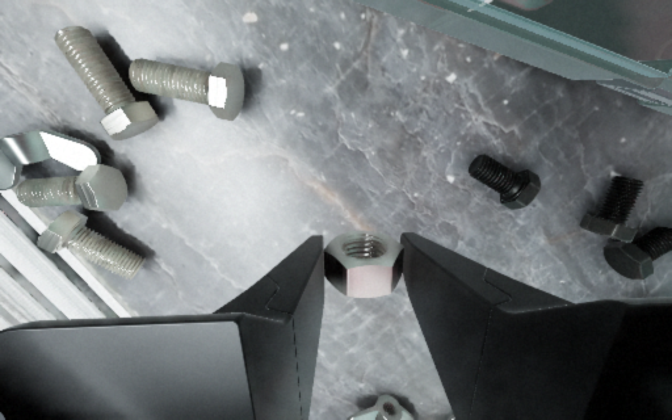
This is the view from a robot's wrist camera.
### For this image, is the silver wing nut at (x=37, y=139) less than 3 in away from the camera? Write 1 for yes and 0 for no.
0

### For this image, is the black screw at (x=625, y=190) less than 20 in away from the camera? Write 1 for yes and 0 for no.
1

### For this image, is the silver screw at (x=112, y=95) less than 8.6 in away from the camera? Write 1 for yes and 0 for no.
1

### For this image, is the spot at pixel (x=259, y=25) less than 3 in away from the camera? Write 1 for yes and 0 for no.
0

